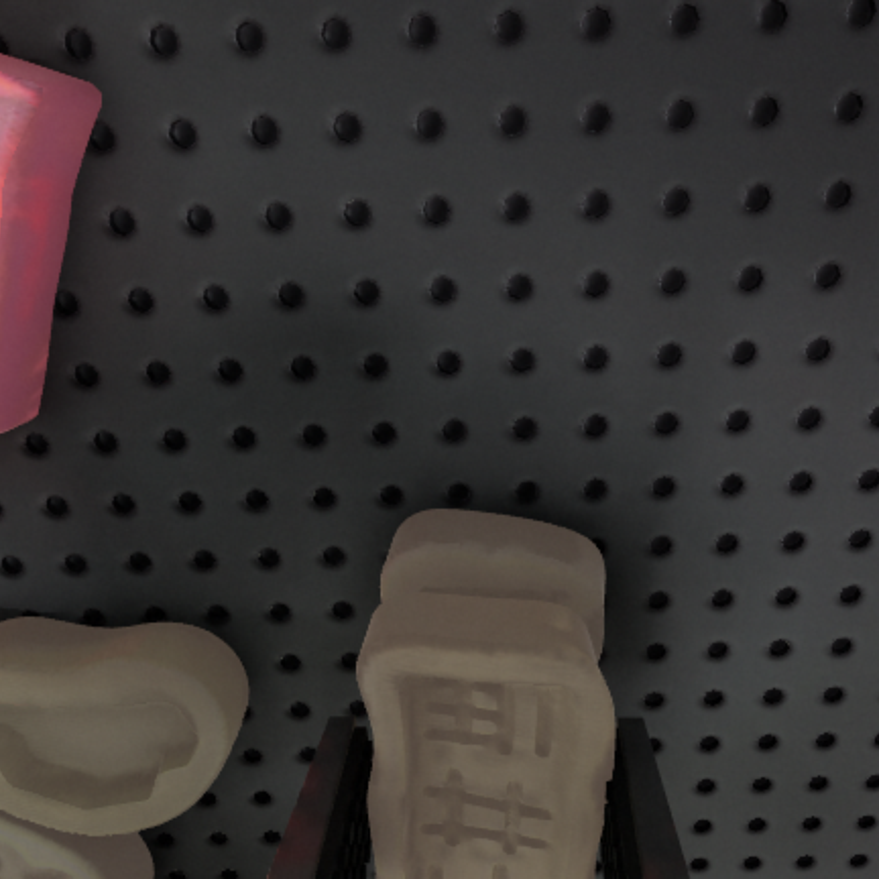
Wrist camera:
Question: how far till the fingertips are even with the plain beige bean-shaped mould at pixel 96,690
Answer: 1.7 centimetres.

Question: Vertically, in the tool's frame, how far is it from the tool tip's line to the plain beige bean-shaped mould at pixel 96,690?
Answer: Up: 0.2 centimetres.

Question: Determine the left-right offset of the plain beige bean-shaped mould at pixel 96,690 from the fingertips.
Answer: Left: 7.6 centimetres.

